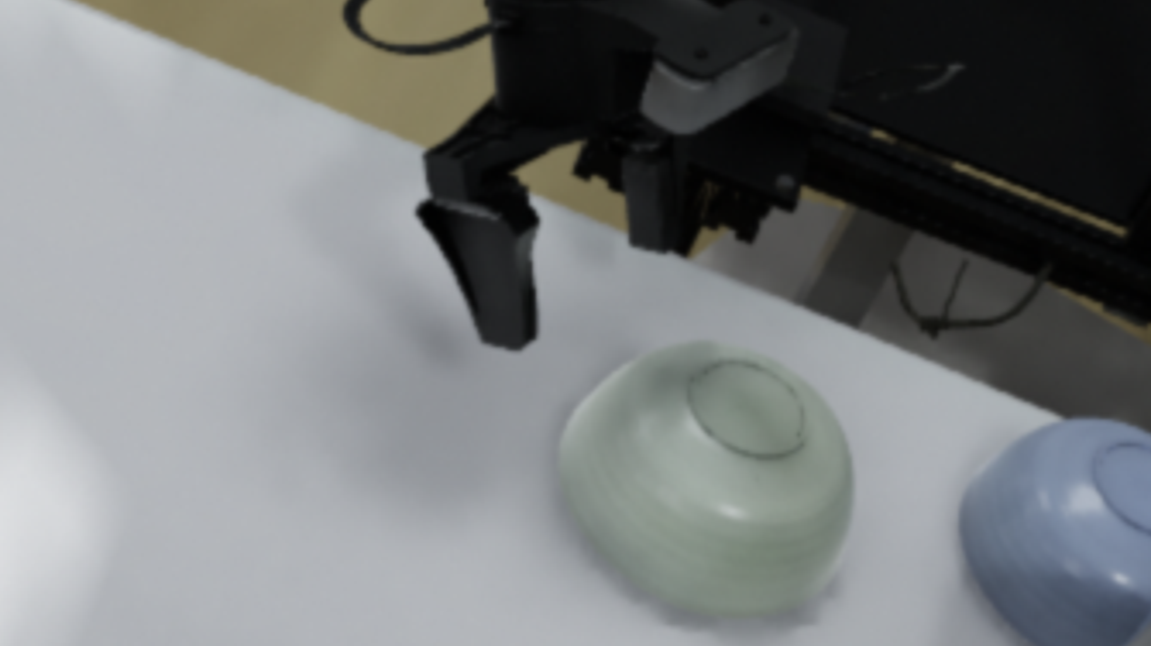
A grasp on the green bowl at (x=726, y=475) requires a jaw opening of about 12 centimeters.
The green bowl at (x=726, y=475) is at a depth of 98 centimeters.
